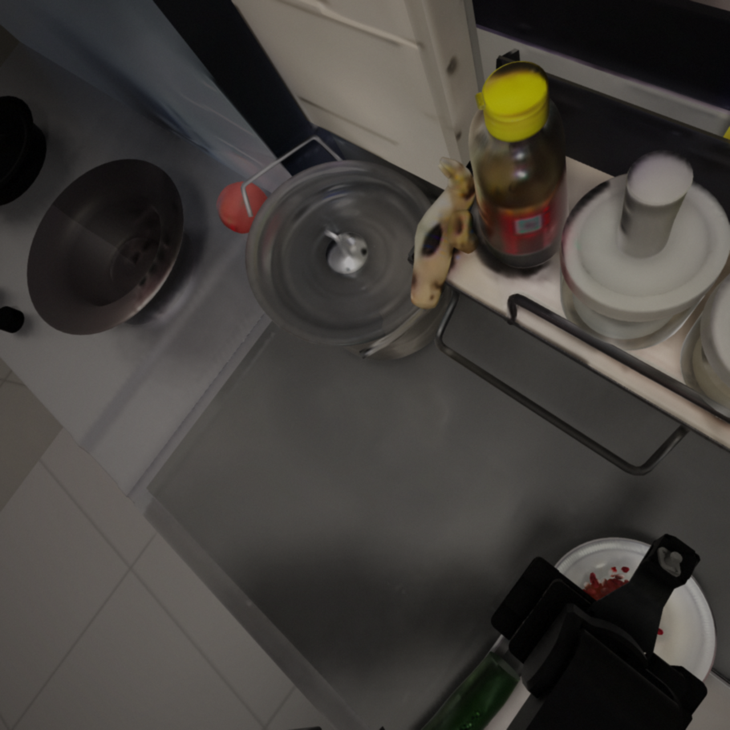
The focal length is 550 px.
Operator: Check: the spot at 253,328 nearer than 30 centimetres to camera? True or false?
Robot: False
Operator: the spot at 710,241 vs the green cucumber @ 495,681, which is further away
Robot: The green cucumber @ 495,681
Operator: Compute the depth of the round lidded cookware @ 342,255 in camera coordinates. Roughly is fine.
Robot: About 59 centimetres
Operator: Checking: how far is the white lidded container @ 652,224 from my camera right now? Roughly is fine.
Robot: About 24 centimetres
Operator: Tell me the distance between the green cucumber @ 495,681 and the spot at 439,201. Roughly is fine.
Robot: About 45 centimetres
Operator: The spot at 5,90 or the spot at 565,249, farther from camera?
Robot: The spot at 5,90
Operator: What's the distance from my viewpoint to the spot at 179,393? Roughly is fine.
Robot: About 78 centimetres
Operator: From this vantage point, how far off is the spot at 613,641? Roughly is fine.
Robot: About 34 centimetres
